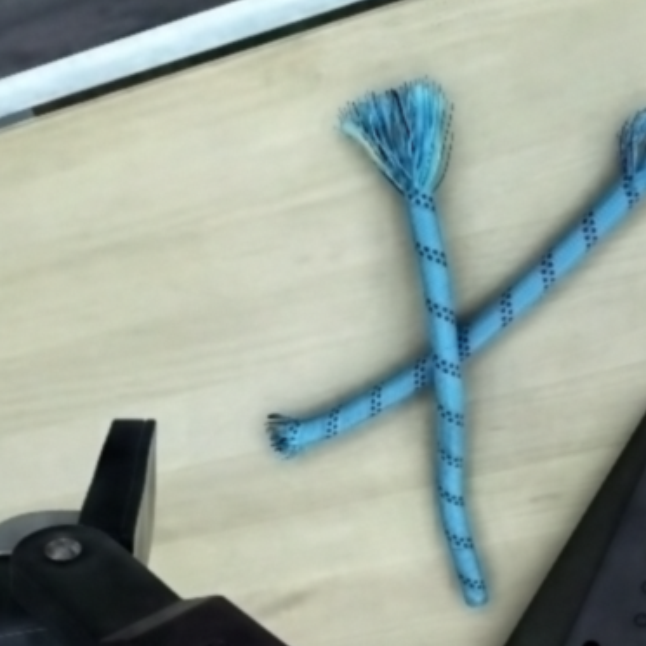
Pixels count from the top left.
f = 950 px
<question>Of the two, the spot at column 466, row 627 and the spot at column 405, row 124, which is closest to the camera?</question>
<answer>The spot at column 405, row 124</answer>
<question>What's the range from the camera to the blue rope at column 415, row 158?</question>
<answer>421 mm</answer>
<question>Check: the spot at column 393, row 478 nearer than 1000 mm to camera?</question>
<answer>Yes</answer>
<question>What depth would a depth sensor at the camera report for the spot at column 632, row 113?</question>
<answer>431 mm</answer>
